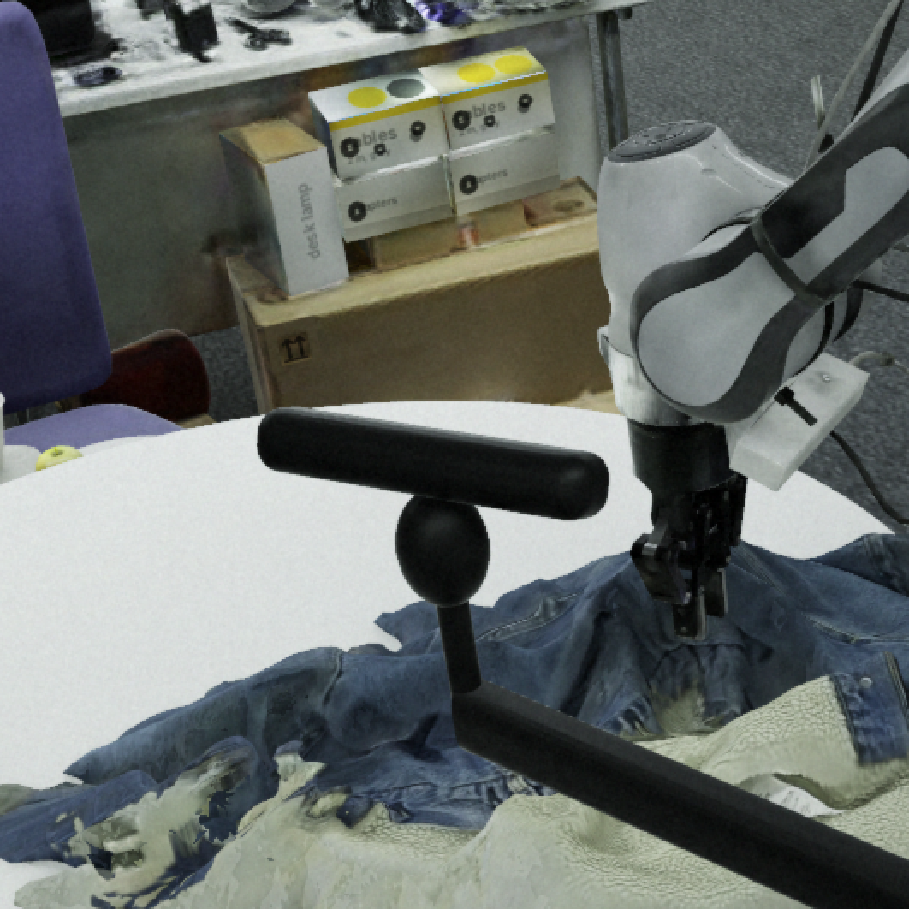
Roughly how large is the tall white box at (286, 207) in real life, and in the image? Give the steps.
Physical size: about 28.8 cm
Edge pixels: (267, 116), (304, 292)
Size in pixels = sqrt((304 - 267)^2 + (292 - 116)^2) = 180 px
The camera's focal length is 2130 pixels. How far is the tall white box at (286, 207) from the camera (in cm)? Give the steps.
Distance = focal length * physical size / size in pixels = 2130 * 28.8 / 180 = 340.8 cm
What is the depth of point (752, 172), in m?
1.280
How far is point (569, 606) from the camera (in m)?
1.715
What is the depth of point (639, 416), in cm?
137.3
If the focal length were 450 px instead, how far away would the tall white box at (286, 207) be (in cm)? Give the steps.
Distance = focal length * physical size / size in pixels = 450 * 28.8 / 180 = 72.0 cm
